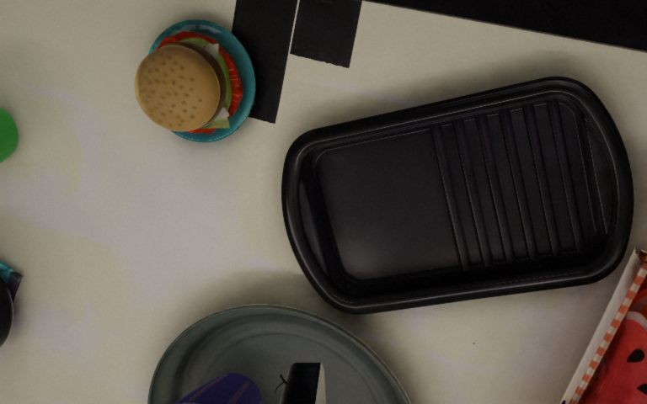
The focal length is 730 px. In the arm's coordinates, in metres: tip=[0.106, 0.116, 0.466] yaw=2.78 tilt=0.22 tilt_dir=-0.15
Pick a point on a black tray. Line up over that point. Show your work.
Black tray: pixel (431, 220)
Spot straight below the gripper: (533, 117)
Error right in the image ≈ -0.075 m
Error up in the image ≈ -0.081 m
Image right, in the arm's axes = (cos(yaw), sin(yaw)) = (cos(2.78), sin(2.78)) = (-0.935, 0.354)
Image up, in the arm's axes = (-sin(yaw), cos(yaw)) = (-0.354, -0.935)
Move = error right × image right + error up × image up = -0.075 × (-0.935, 0.354) + (-0.081) × (-0.354, -0.935) = (0.099, 0.049) m
Goal = tip + move = (0.106, 0.116) + (0.099, 0.049) = (0.205, 0.165) m
Distance to move = √(0.099² + 0.049²) = 0.110 m
Lined up before moving (within 0.02 m)? 0.110 ≥ 0.02, so no
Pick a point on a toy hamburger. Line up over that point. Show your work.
Toy hamburger: pixel (205, 87)
Spot straight below the gripper: (533, 117)
Error right in the image ≈ -0.233 m
Error up in the image ≈ 0.033 m
Image right, in the arm's axes = (cos(yaw), sin(yaw)) = (cos(2.78), sin(2.78)) = (-0.935, 0.354)
Image up, in the arm's axes = (-sin(yaw), cos(yaw)) = (-0.354, -0.935)
Move = error right × image right + error up × image up = -0.233 × (-0.935, 0.354) + 0.033 × (-0.354, -0.935) = (0.206, -0.113) m
Goal = tip + move = (0.106, 0.116) + (0.206, -0.113) = (0.312, 0.003) m
Distance to move = √(0.206² + (-0.113)²) = 0.235 m
Lined up before moving (within 0.02 m)? 0.235 ≥ 0.02, so no
